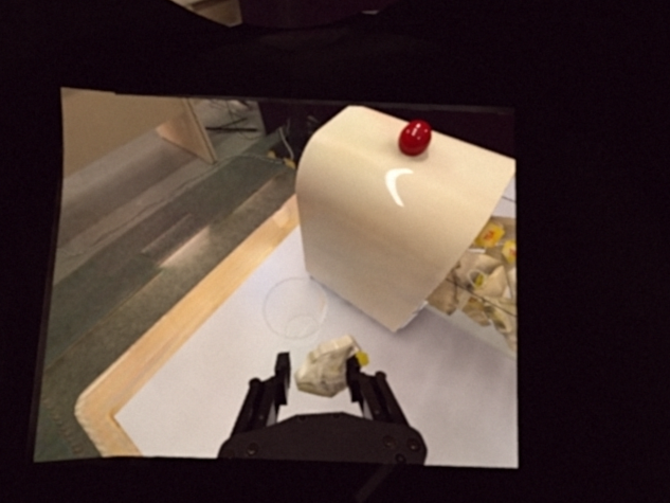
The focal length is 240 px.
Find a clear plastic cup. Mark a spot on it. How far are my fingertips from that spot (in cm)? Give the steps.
Where the fingertips would meet: at (316, 359), depth ≈ 17.4 cm
Clear plastic cup: at (292, 302), depth ≈ 31.9 cm
Ahead = object depth − fingertip depth = 31.9 − 17.4 = 14.5 cm
Right of the fingertips ≈ -3.0 cm
Down from the fingertips ≈ -2.2 cm
Total distance = √(ahead² + right² + down²) = √(14.5² + (-3.0)² + (-2.2)²) = 15.0 cm
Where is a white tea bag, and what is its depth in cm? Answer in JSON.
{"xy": [328, 372], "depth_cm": 15.4}
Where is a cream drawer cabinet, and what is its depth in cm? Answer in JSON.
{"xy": [365, 174], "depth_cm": 19.2}
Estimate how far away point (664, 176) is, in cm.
1.0
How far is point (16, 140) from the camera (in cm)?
1.1
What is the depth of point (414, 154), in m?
0.186
